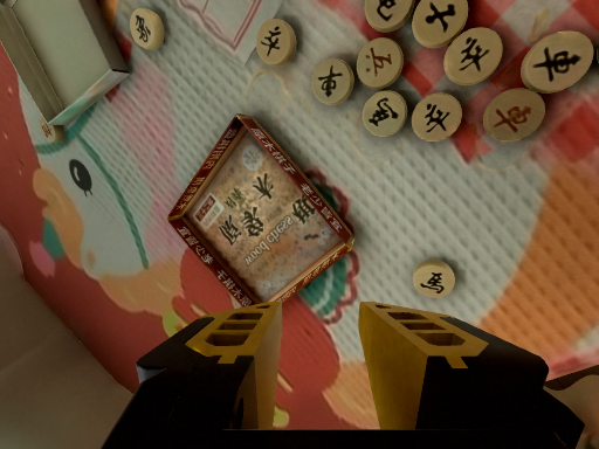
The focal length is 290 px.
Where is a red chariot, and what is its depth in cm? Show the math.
Location: (520, 115)
Endpoints: (496, 97), (532, 133)
Apparent span = sqrt((532 - 496)^2 + (133 - 97)^2) = 51 px
Physical span: about 2.6 cm
Depth = focal length * physical span / apparent span = 290 * 2.6 / 51 = 14.8 cm
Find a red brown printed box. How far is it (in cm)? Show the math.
Location: (277, 222)
Endpoints: (204, 161), (308, 283)
Apparent span = sqrt((308 - 204)^2 + (283 - 161)^2) = 160 px
Physical span: about 13.0 cm
Depth = focal length * physical span / apparent span = 290 * 13.0 / 160 = 23.6 cm
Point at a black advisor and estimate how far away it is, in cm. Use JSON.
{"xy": [429, 19], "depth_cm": 15.1}
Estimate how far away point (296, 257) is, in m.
0.247
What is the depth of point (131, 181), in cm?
29.8
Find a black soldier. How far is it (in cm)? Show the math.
Location: (469, 54)
Endpoints: (455, 38), (491, 74)
Apparent span = sqrt((491 - 455)^2 + (74 - 38)^2) = 51 px
Physical span: about 2.6 cm
Depth = focal length * physical span / apparent span = 290 * 2.6 / 51 = 14.8 cm
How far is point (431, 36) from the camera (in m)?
0.154
